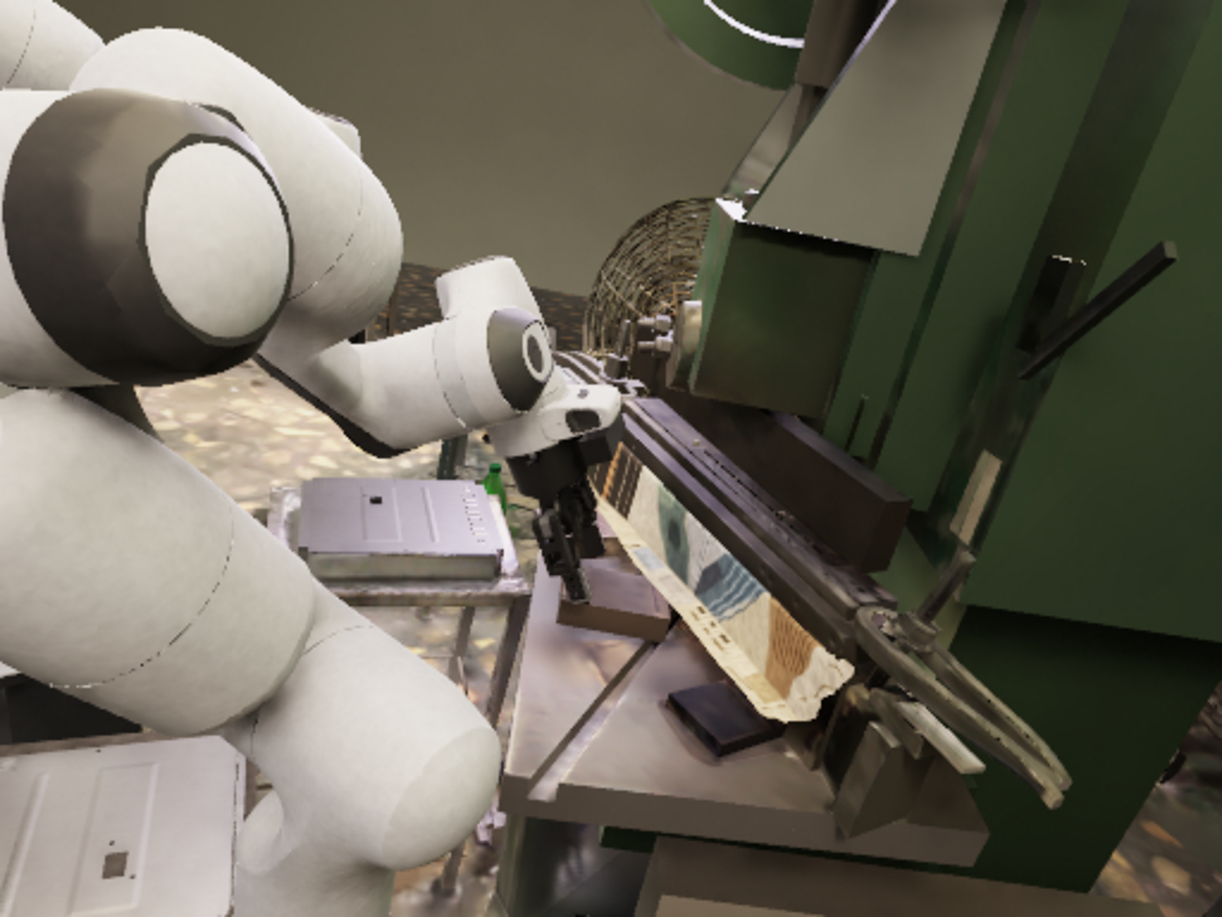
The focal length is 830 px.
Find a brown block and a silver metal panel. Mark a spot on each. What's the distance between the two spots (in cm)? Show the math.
Brown block: at (619, 600), depth ≈ 87.9 cm
Silver metal panel: at (416, 509), depth ≈ 135.0 cm
Gap in the image plane ≈ 33.3 cm
Depth gap = 135.0 - 87.9 = 47.1 cm
Distance = √(gap in the image plane² + depth gap²) = √(33.3² + 47.1²) = 57.7 cm
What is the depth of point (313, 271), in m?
0.431
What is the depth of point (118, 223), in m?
0.257
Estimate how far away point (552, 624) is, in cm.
87.1
